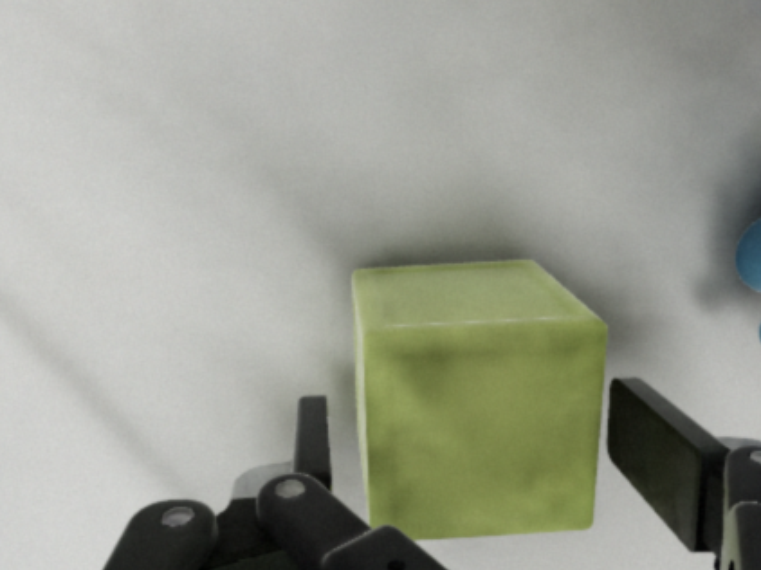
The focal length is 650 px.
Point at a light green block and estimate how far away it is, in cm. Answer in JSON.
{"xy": [433, 442], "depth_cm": 15.0}
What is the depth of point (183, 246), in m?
0.19
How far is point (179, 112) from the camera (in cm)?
18.1
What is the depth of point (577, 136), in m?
0.18
